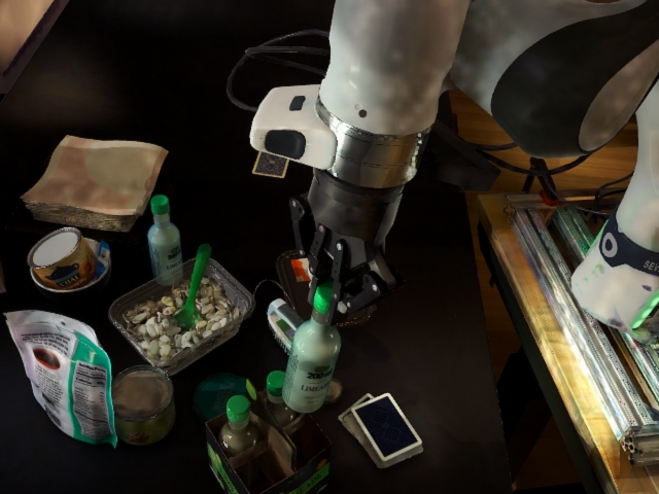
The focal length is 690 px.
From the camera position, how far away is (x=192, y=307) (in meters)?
1.020

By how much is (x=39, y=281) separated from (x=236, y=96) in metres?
0.654

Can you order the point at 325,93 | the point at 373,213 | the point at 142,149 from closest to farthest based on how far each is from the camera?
1. the point at 325,93
2. the point at 373,213
3. the point at 142,149

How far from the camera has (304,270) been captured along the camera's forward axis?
1.151m

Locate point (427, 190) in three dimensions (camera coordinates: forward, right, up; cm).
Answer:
(133.4, 19.1, 10.9)

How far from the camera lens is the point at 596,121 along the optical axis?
1.413 ft

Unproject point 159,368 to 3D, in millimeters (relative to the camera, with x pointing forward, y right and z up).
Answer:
(920, -228, -163)

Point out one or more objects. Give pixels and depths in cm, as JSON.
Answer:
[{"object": "clear plastic box", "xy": [237, 293], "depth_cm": 103.8}, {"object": "bottle", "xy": [302, 374], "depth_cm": 68.5}]

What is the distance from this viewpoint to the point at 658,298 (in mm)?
930

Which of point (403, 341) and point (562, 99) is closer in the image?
point (562, 99)

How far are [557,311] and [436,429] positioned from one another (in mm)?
274

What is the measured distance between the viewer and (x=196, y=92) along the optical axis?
151.2 centimetres

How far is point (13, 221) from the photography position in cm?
112.7

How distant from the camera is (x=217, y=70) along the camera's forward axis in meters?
1.583

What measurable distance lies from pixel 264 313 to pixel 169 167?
1.183ft

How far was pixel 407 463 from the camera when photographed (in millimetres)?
920

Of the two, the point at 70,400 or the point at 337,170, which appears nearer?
the point at 337,170

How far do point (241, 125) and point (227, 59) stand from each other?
0.269m
